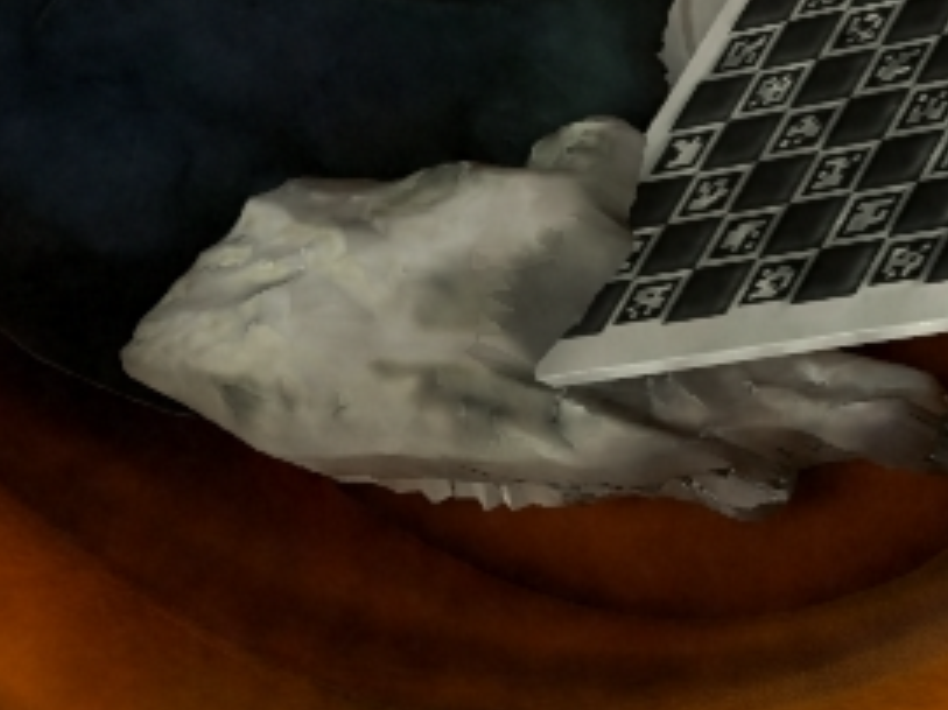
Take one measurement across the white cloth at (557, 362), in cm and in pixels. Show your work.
True span ≈ 9.8 cm
Edge pixels: (551, 506), (567, 126)
Apparent span = √((567 − 551)² + (506 − 126)²) = 380 px
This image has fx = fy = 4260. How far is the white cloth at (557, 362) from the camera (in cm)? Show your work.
Distance from the camera = focal length × true span ÷ apparent span = 4260 × 9.8 ÷ 380 = 109.9 cm
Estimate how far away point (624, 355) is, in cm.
104.6
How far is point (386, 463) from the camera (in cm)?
104.5
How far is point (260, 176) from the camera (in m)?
1.086
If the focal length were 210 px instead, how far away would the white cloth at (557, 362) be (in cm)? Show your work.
Distance from the camera = focal length × true span ÷ apparent span = 210 × 9.8 ÷ 380 = 5.4 cm
